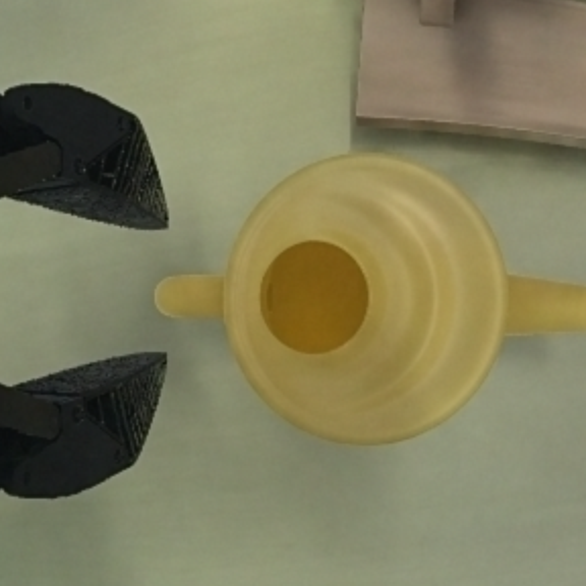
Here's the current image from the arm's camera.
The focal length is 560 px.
range the yellow watering can @ (x=314, y=300) to the spot at pixel (x=72, y=11):
253 mm
depth to the yellow watering can @ (x=314, y=300):
294 mm
straight-line distance the spot at pixel (x=64, y=574) to the spot at pixel (x=338, y=540):
190 mm
